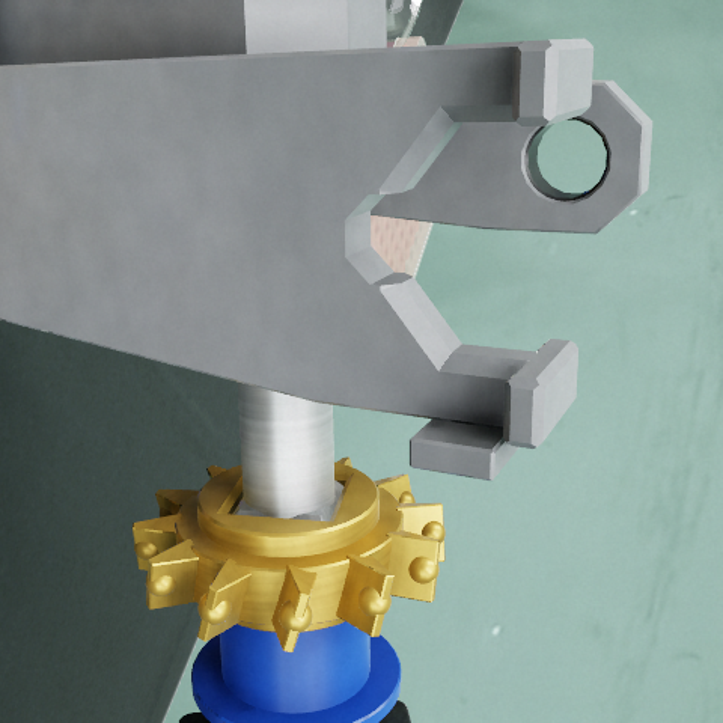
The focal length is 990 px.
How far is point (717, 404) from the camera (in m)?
0.744
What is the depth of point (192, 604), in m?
0.453
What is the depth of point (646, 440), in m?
0.746
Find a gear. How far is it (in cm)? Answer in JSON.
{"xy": [187, 549], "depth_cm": 14.3}
